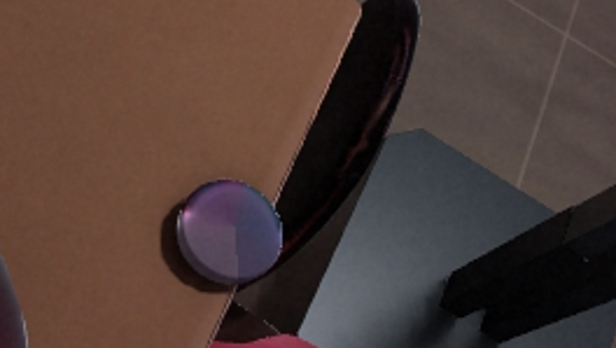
Along the viewing direction, how far away is the small round disc at column 243, row 218? Reply in plain English.
The scene depth at the small round disc at column 243, row 218 is 43.4 centimetres.

Along the viewing direction, how far away is the spot at pixel column 117, row 73? Reply in plain English.
The scene depth at the spot at pixel column 117, row 73 is 45.5 centimetres.

Along the viewing direction, how far away is the spot at pixel column 211, row 3? Reply in plain English.
The scene depth at the spot at pixel column 211, row 3 is 49.8 centimetres.

Along the viewing direction, how far away is the spot at pixel column 519, row 318? Reply in plain English.
The scene depth at the spot at pixel column 519, row 318 is 159.5 centimetres.

Along the viewing direction, how far away is the spot at pixel column 423, row 202? Reply in plain English.
The scene depth at the spot at pixel column 423, row 202 is 175.6 centimetres.

